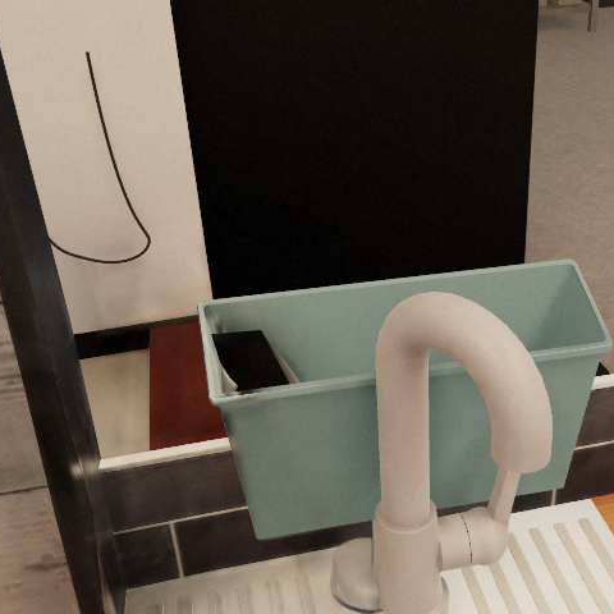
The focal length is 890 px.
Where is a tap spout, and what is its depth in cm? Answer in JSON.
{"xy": [402, 346], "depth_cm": 41.7}
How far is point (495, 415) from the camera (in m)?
0.381
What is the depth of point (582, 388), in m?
0.508
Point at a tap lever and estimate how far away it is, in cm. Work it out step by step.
Position in the image: (494, 531)
Opposite edges: (463, 512), (508, 521)
Size in the image = √((508 - 463)² + (521 - 512)²) = 46 px
Actual size ≈ 2.7 cm
Distance = focal length · actual size / size in the image = 890 · 2.7 / 46 = 52.2 cm
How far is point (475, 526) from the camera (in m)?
0.505
